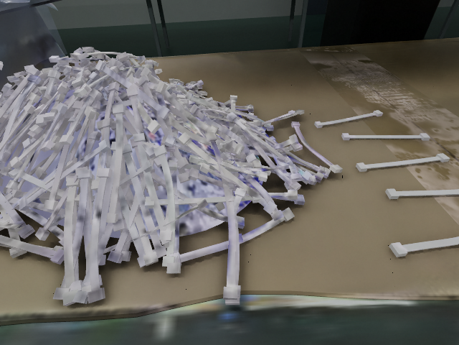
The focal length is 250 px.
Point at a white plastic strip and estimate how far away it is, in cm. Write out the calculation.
Position in the image: (424, 136)
Endpoints: (342, 136), (429, 136)
Apparent size = 429 - 342 = 87 px
True size ≈ 7.2 cm
Distance = focal length * true size / apparent size = 250 * 7.2 / 87 = 20.7 cm
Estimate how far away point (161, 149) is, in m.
0.150
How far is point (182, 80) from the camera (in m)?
0.339
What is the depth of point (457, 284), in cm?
12.1
